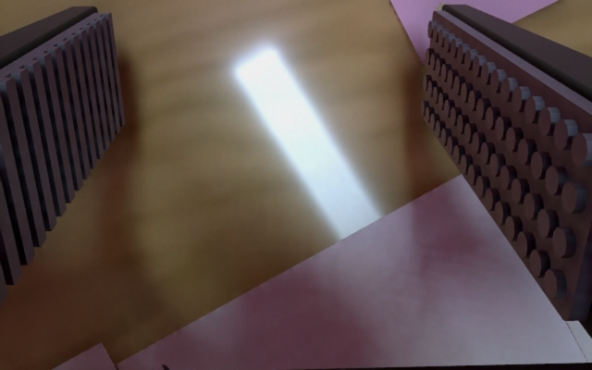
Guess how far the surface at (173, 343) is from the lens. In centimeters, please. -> 14 cm
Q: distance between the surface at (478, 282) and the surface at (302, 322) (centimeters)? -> 4 cm
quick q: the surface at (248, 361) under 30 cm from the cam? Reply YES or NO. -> YES
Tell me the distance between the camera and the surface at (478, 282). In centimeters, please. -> 14 cm
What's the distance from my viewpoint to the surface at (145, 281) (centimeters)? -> 14 cm
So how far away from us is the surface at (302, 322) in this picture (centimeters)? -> 14 cm
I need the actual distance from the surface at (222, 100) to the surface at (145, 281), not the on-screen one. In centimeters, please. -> 5 cm
